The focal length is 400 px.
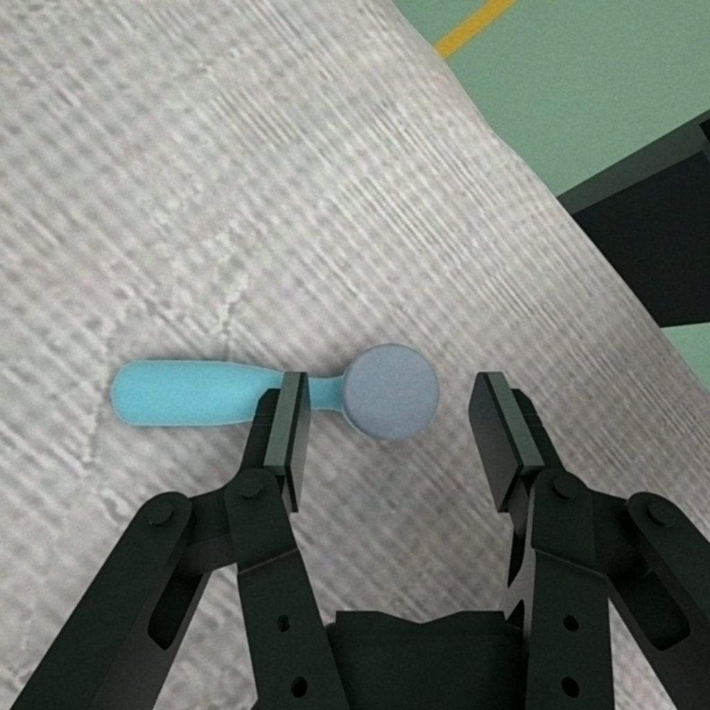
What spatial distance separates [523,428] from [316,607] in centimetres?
6.8

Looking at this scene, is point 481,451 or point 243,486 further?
point 481,451

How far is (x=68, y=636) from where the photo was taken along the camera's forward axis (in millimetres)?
69

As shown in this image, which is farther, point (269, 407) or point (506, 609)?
point (269, 407)

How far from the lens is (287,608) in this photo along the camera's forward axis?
2.66 inches

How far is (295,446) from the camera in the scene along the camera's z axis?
0.340 feet

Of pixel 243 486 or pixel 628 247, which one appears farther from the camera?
pixel 628 247

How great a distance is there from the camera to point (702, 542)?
3.20 inches

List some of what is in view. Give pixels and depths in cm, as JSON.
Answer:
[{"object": "teal toy hammer", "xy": [162, 401], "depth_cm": 14.8}]

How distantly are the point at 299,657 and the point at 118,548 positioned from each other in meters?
0.04

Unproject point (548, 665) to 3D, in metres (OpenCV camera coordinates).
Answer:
(0.030, 0.048, 0.062)

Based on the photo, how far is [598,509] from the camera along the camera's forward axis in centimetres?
9.2

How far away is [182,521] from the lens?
0.09 metres

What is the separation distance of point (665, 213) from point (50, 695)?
421mm

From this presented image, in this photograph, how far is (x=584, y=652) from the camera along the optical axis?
6.3 centimetres

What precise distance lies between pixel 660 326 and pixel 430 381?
37.8 centimetres

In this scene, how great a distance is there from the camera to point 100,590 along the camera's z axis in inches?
2.93

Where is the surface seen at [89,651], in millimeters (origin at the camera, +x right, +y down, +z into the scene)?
(-45, 50, 67)
